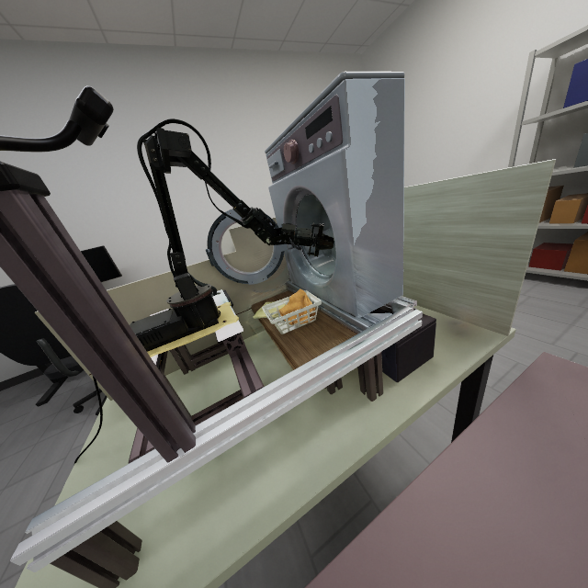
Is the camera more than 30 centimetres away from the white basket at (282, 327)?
Yes
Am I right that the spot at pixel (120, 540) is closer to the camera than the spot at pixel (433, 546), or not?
No
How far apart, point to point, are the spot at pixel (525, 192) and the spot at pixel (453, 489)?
58.1 centimetres or so.
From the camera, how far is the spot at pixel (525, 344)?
I'd estimate 136.0 centimetres.
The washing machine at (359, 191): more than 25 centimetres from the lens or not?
Yes
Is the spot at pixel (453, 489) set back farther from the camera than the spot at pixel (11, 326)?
No
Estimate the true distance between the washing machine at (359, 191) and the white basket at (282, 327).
38.8 centimetres
